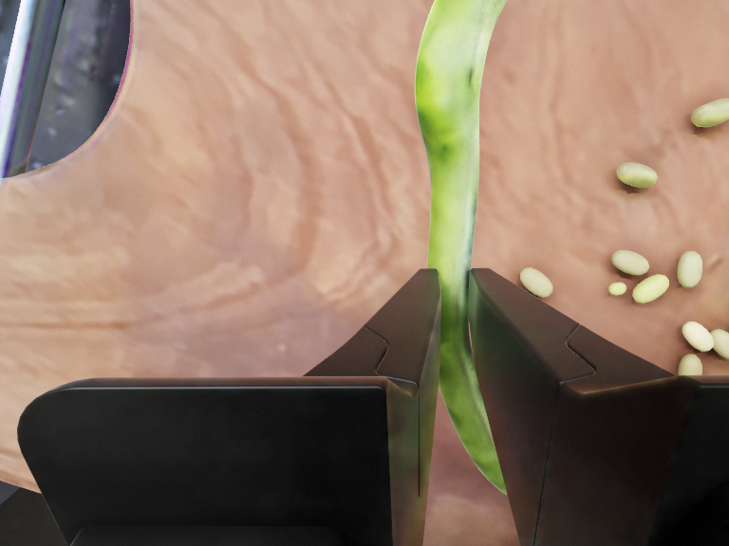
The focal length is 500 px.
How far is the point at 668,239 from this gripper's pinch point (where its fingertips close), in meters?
0.086

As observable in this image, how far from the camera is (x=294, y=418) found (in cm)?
3.7

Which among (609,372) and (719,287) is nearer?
(609,372)

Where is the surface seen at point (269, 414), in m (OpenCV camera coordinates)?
(-0.007, 0.010, 0.037)

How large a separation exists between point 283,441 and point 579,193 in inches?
5.37

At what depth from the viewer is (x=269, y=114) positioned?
150mm

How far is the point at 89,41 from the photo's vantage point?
17.8cm

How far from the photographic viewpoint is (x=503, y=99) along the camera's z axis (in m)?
0.144

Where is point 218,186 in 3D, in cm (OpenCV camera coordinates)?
(-4.4, -2.7, 15.6)

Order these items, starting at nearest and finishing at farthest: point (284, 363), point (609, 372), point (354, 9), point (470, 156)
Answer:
point (609, 372)
point (470, 156)
point (354, 9)
point (284, 363)

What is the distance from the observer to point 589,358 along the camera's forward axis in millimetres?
63

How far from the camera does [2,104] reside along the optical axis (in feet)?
0.517

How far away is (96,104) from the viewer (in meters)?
0.183

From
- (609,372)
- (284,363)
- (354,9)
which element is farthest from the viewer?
(284,363)

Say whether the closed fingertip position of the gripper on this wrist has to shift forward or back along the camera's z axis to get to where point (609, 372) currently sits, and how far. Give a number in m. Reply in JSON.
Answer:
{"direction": "back", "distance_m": 0.051}

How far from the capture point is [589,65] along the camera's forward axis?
14.0 cm

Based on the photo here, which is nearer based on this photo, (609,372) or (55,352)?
(609,372)

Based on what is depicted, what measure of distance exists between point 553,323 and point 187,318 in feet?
0.416

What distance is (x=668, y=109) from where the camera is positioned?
0.141m

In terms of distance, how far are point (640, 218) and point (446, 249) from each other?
3.22 inches

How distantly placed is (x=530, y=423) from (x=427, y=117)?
56 millimetres

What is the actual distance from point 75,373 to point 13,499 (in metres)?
0.167

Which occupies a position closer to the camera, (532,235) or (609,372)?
(609,372)

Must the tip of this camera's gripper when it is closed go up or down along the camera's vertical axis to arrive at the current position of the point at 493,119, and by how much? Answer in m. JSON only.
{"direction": "up", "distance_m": 0.049}

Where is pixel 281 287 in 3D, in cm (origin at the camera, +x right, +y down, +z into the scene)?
(-2.6, 0.5, 16.2)

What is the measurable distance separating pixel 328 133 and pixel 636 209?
0.096 meters

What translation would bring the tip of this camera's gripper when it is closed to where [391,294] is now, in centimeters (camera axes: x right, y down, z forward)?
(-1.0, 0.3, 5.0)
